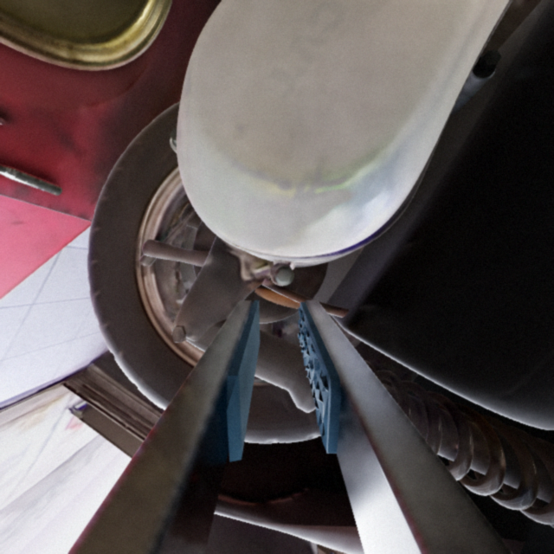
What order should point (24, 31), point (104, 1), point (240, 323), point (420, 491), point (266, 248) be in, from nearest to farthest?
point (420, 491), point (240, 323), point (266, 248), point (24, 31), point (104, 1)

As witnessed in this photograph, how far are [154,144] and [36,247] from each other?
17.41 inches

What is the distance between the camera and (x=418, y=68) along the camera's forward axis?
0.243 feet

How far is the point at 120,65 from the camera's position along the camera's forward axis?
0.752 ft

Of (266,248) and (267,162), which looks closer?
(267,162)

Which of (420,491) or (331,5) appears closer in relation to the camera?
(420,491)

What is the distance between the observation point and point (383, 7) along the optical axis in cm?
7.5

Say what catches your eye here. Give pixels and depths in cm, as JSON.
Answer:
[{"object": "rounded cover panel", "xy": [319, 165], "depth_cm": 7.8}]

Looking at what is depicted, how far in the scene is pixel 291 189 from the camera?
3.20 inches

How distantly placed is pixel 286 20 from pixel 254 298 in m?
0.184

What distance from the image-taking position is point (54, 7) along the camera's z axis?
0.582 feet

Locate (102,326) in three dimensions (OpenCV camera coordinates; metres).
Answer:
(-0.190, 0.054, 0.226)

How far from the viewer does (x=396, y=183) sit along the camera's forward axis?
0.088 meters

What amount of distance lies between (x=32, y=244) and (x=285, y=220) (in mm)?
617

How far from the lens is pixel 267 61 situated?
3.11 inches

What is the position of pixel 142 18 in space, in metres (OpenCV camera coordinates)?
(-0.149, -0.285, 0.229)

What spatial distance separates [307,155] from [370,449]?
0.086 m

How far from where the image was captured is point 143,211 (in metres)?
0.240
